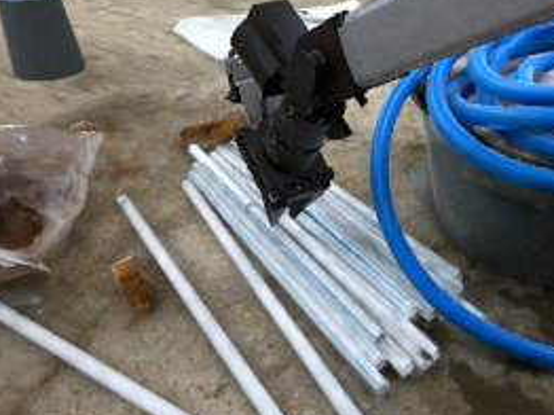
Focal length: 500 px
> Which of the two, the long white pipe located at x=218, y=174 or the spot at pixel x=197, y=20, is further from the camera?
the spot at pixel x=197, y=20
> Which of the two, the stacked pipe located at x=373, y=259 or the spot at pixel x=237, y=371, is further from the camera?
the stacked pipe located at x=373, y=259
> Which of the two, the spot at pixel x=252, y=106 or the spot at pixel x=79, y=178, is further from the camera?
the spot at pixel x=79, y=178
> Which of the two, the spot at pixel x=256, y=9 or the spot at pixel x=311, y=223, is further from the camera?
the spot at pixel x=311, y=223
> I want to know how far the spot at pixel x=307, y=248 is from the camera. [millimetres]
615 mm
